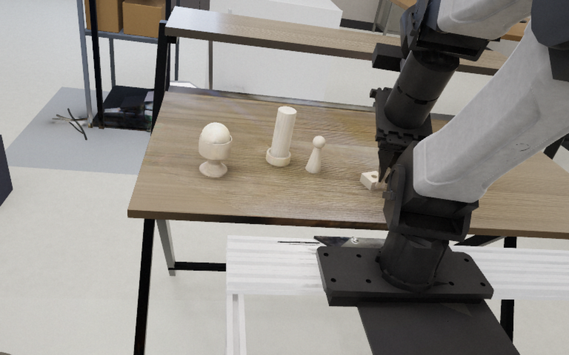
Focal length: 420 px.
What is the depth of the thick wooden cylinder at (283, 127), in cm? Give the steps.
Actual span ≈ 8.1 cm
Opposite edges: (278, 157), (288, 106)
Span in pixels = √((288 - 278)² + (157 - 106)²) = 52 px
Depth = focal length × actual span / span in pixels = 420 × 8.1 / 52 = 65.4 cm
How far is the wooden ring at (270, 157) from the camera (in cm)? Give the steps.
Actual span ≈ 3.9 cm
Opposite edges: (266, 155), (289, 160)
Span in pixels = √((289 - 266)² + (160 - 155)²) = 24 px
Depth = focal length × actual span / span in pixels = 420 × 3.9 / 24 = 68.2 cm
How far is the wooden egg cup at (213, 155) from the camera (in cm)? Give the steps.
Actual span ≈ 3.8 cm
Opposite edges: (201, 155), (228, 157)
Span in pixels = √((228 - 201)² + (157 - 155)²) = 27 px
Depth = focal length × actual span / span in pixels = 420 × 3.8 / 27 = 59.1 cm
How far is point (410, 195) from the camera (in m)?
0.41
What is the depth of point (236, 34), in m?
0.81
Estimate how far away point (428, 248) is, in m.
0.44
